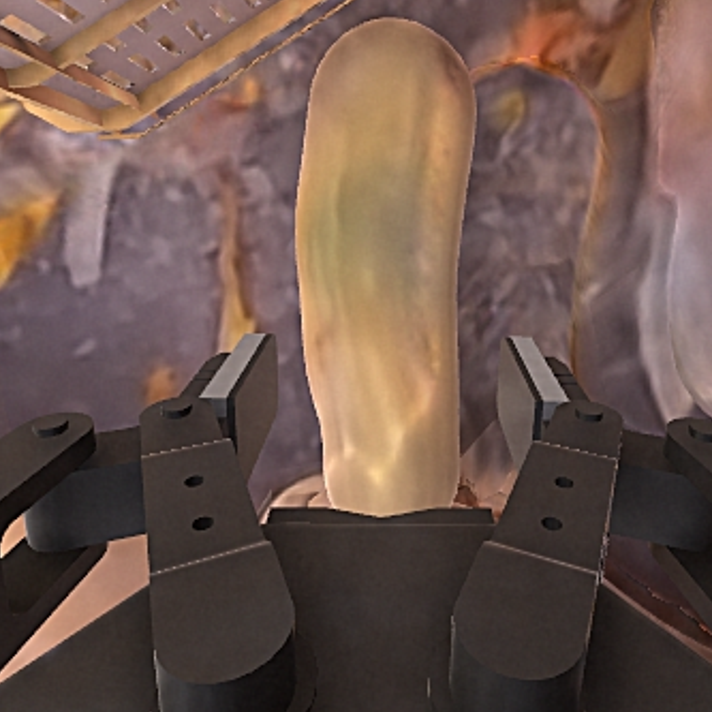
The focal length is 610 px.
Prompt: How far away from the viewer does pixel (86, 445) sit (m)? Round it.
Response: 0.11 m

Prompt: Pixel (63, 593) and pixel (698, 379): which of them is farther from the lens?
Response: Pixel (698, 379)

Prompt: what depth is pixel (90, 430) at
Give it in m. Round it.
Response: 0.11 m

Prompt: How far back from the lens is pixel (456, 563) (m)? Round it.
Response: 0.08 m

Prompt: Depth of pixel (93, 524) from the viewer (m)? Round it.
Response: 0.11 m

